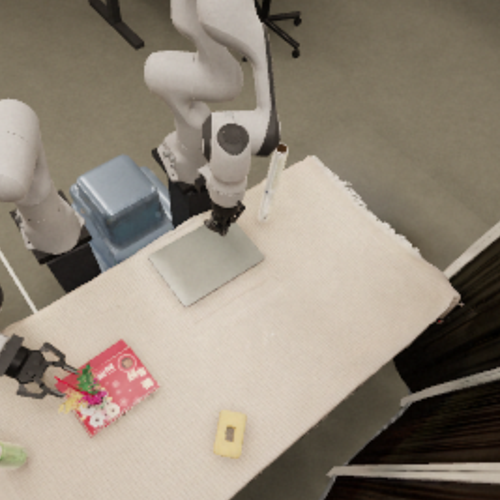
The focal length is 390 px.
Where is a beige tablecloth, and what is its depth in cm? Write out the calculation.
Position in the image: (214, 351)
Edges: (112, 268), (262, 471)
Size in pixels = sqrt((262 - 112)^2 + (471 - 268)^2) = 252 px
Actual size: about 71.1 cm
Depth = focal length * actual size / size in pixels = 390 * 71.1 / 252 = 110.0 cm
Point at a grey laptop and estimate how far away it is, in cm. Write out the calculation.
Position in the image: (235, 251)
Edges: (166, 282), (245, 234)
Size in pixels = sqrt((245 - 166)^2 + (282 - 234)^2) = 92 px
Actual size: about 29.5 cm
Depth = focal length * actual size / size in pixels = 390 * 29.5 / 92 = 125.1 cm
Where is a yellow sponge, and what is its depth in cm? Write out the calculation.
Position in the image: (231, 448)
Edges: (226, 456), (233, 412)
Size in pixels = sqrt((233 - 226)^2 + (456 - 412)^2) = 45 px
Actual size: about 10.8 cm
Depth = focal length * actual size / size in pixels = 390 * 10.8 / 45 = 93.6 cm
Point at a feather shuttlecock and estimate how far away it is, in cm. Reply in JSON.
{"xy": [90, 399], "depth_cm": 95.2}
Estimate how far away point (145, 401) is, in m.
1.04
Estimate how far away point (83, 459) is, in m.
0.97
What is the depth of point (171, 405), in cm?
103.8
